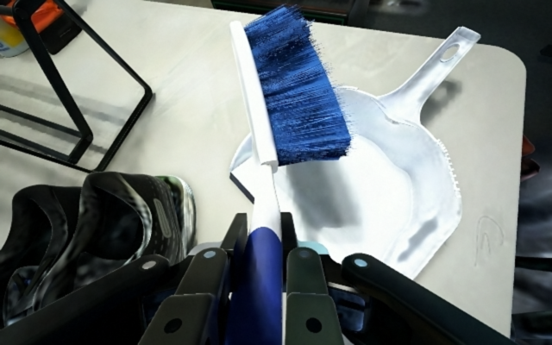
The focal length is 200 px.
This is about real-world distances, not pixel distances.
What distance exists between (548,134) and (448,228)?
5.102 ft

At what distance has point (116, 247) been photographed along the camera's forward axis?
0.24 metres

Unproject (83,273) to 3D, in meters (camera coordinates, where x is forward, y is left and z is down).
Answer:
(0.197, 0.189, 0.099)

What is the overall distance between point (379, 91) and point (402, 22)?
1656 millimetres

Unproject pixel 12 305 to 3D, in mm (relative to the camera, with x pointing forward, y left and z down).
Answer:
(201, 264, 134)

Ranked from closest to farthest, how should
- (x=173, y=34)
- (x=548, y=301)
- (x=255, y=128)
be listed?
(x=255, y=128) < (x=173, y=34) < (x=548, y=301)

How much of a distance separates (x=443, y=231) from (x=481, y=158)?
140mm

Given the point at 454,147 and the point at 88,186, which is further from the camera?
the point at 454,147

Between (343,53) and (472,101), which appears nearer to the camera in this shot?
(472,101)

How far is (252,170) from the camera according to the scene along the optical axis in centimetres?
28.6

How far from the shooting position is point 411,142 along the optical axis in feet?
0.78

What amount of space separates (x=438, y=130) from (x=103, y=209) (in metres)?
0.43

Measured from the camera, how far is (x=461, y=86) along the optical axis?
29.7cm

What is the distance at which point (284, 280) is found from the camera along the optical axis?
0.274 feet

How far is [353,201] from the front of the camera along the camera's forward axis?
261mm

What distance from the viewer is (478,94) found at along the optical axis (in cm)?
28.9

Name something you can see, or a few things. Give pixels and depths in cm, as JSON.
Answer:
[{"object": "black wire rack", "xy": [27, 10], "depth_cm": 21.8}]

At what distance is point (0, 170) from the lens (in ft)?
1.21
